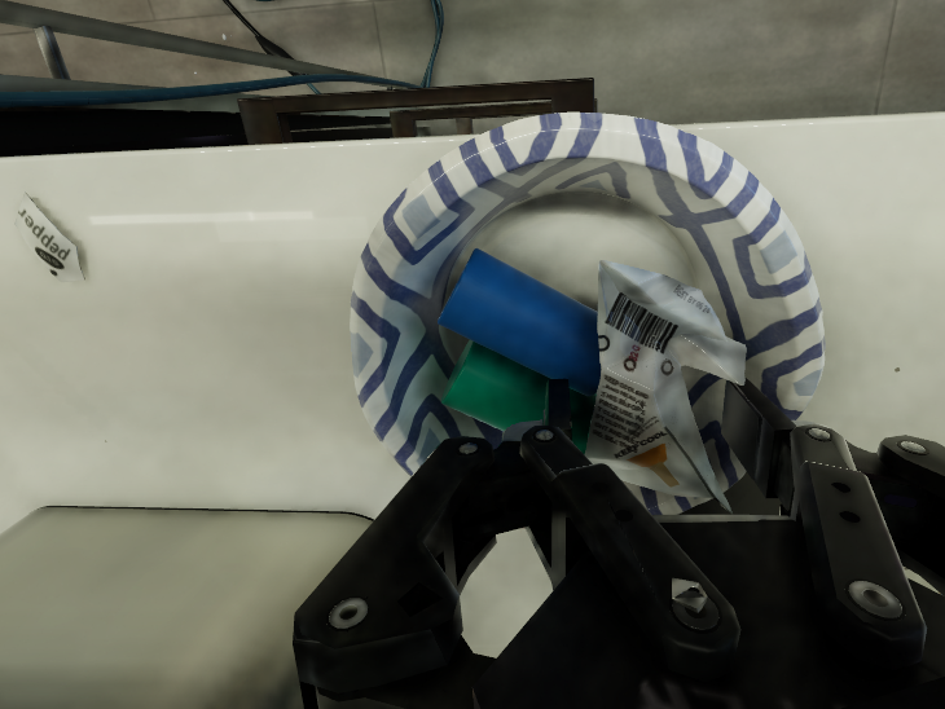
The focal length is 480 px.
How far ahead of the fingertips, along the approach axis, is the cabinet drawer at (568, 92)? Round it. About 14cm.
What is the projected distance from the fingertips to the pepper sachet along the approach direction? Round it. About 5cm.
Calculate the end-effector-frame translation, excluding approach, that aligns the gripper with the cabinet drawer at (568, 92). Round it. Left: 2cm, up: 12cm.
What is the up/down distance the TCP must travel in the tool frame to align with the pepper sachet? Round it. Up: 6cm.
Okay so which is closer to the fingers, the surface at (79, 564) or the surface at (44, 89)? The surface at (79, 564).
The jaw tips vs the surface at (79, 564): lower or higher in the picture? Higher.
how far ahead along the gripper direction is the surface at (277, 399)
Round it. About 5cm.
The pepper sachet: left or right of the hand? Left.
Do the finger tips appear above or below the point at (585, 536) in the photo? Above.
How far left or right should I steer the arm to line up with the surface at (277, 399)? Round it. Left: 16cm.
